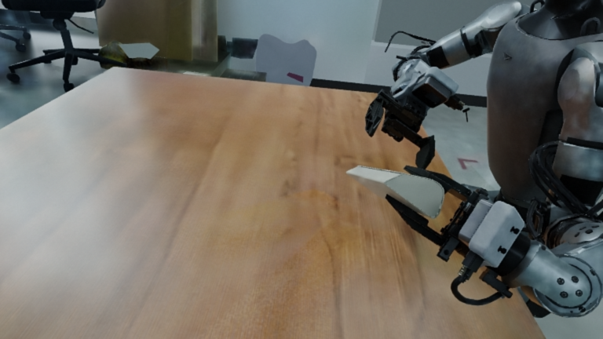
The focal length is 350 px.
1. Need depth of the spot at x=519, y=212 from the camera.
The depth is 66.8 cm.
2. Need the camera-distance difference: the spot at x=500, y=174 minus the pale grey oblong block at x=422, y=202.
About 29.4 cm further away.
3. So how far is the spot at x=486, y=21 from the pale grey oblong block at x=422, y=202?
Around 48.1 cm, point to point.
4. How far is the spot at x=486, y=21 from me, looking through this camera?
Around 65.2 cm.
5. How far does the spot at x=439, y=65 lie from the point of view of this shot?
The depth is 73.8 cm.
6. Depth of the spot at x=530, y=257 from the viewer?
About 33.0 cm from the camera.
